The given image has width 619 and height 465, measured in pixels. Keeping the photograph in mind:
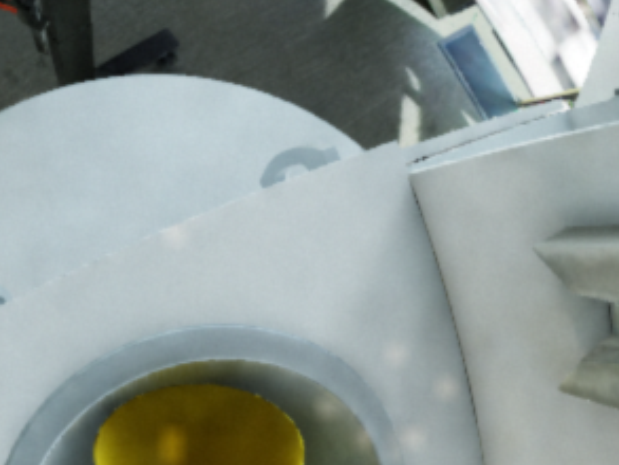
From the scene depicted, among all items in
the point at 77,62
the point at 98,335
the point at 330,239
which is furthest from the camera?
the point at 77,62

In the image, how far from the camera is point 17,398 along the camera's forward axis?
13.2cm

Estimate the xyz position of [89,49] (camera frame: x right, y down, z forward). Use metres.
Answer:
(-0.429, -0.404, 0.923)

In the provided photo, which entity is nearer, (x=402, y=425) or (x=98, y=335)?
(x=98, y=335)

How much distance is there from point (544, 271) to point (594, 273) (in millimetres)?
38

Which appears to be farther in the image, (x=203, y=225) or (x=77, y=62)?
(x=77, y=62)

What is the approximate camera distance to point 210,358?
157mm

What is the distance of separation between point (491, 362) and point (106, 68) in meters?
1.250

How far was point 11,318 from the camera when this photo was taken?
13.4 cm

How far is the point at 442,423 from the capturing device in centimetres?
19.7

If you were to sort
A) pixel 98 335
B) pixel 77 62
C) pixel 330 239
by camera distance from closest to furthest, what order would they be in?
pixel 98 335, pixel 330 239, pixel 77 62

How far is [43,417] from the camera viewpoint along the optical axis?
0.435 feet

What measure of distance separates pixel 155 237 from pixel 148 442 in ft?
0.314

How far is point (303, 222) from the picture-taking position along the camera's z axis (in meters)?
0.175

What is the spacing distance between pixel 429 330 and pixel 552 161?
0.090 m

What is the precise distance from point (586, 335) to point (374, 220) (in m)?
0.086

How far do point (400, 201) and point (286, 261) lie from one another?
0.053 m

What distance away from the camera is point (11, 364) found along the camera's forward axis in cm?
13.2

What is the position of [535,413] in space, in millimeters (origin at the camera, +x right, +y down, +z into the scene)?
(89, 62, 167)

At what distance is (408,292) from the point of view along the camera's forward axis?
0.192 m

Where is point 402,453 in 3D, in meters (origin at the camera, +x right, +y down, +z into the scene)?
(0.041, 0.087, 0.186)

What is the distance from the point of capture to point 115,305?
14.8 centimetres
